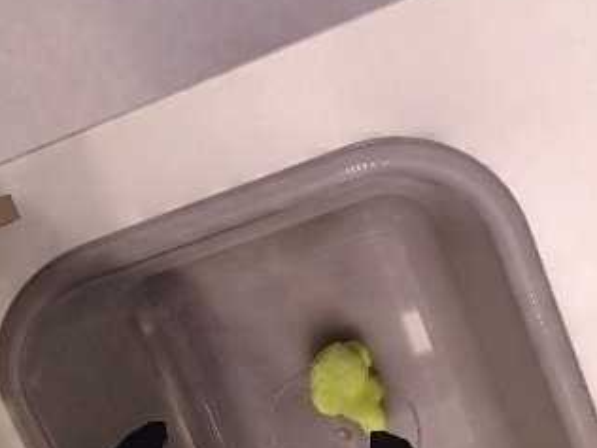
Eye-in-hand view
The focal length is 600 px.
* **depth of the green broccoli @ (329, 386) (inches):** 9.3
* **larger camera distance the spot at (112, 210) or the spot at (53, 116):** spot at (53, 116)
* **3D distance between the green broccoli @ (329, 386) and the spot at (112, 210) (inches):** 4.2
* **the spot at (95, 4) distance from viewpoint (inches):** 34.1
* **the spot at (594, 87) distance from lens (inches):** 6.9
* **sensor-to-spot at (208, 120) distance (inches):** 7.5
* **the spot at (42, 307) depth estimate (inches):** 7.8
